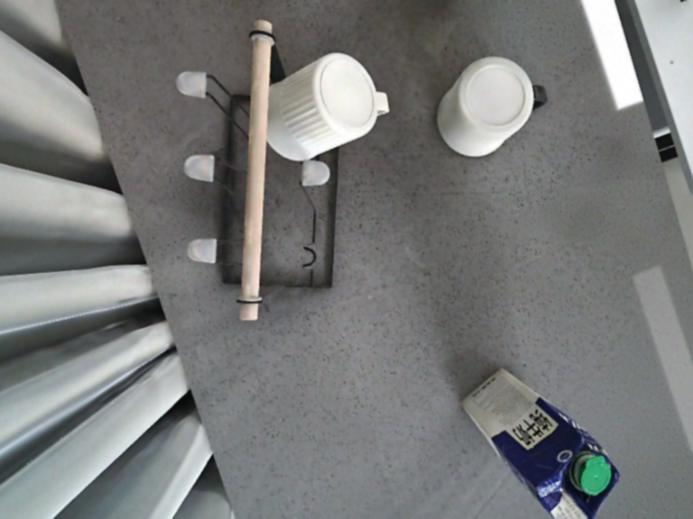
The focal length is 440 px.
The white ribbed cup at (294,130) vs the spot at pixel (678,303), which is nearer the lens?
white ribbed cup at (294,130)
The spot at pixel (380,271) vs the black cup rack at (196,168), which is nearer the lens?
black cup rack at (196,168)
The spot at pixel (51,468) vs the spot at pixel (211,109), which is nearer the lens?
spot at pixel (51,468)
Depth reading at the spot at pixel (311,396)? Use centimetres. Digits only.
54.9
